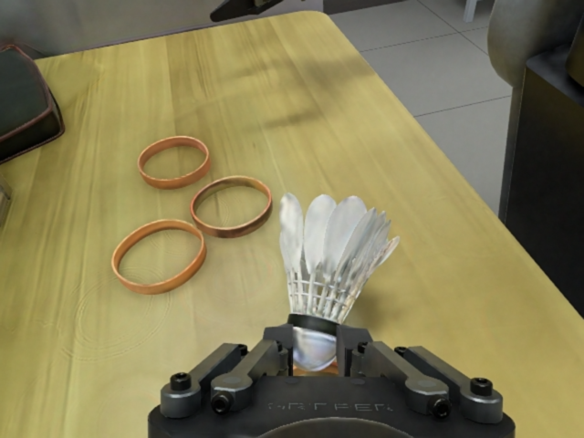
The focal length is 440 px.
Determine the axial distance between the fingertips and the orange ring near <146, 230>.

approximately 0.127 m

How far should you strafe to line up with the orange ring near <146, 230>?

0.131 m to the left

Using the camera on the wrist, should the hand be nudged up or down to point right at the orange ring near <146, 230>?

up

